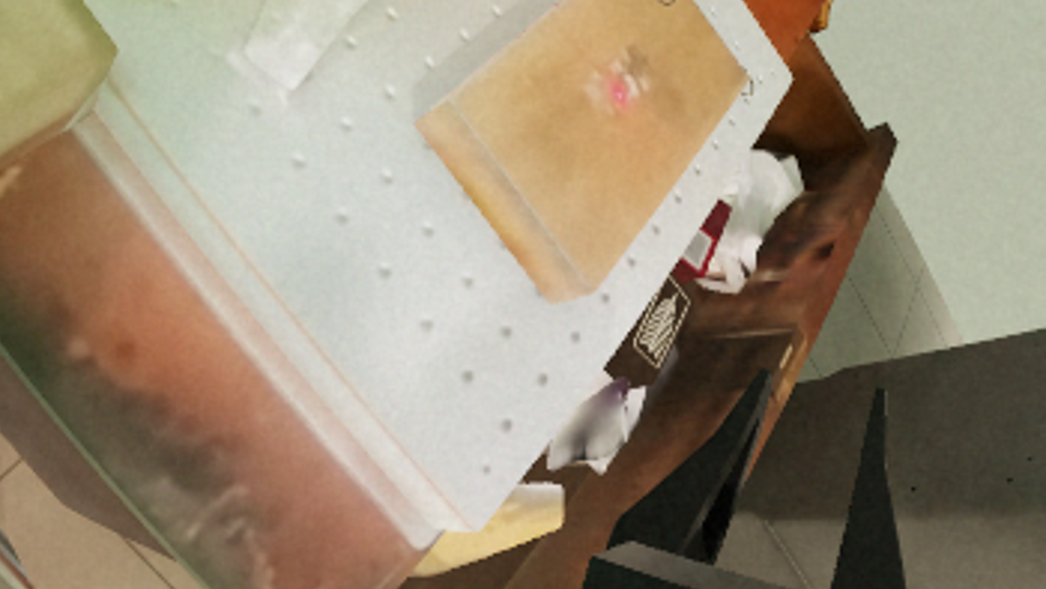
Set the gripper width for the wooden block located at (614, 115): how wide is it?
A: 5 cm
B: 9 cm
B
